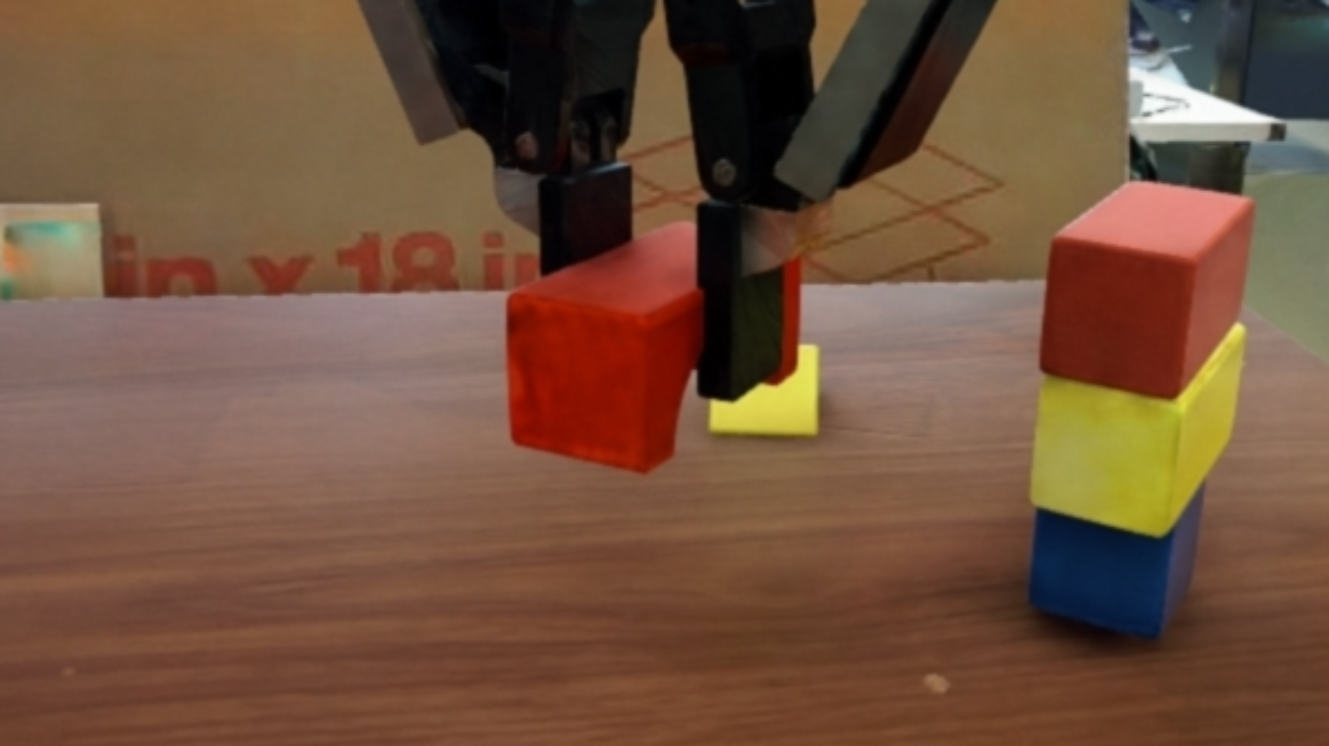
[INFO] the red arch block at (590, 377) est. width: 3.5 centimeters
